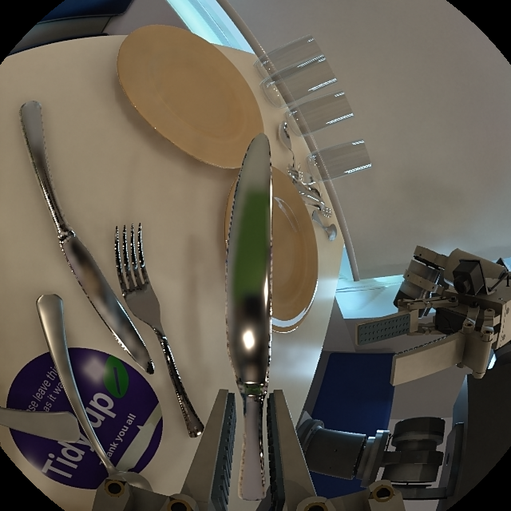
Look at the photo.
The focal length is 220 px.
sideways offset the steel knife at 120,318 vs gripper 9.0 centimetres left
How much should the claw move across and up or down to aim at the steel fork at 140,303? 7.9 centimetres left and 3.4 centimetres up
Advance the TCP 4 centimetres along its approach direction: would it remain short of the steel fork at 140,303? yes
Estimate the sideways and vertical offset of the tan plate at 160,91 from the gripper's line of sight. 9.3 centimetres left and 23.0 centimetres up
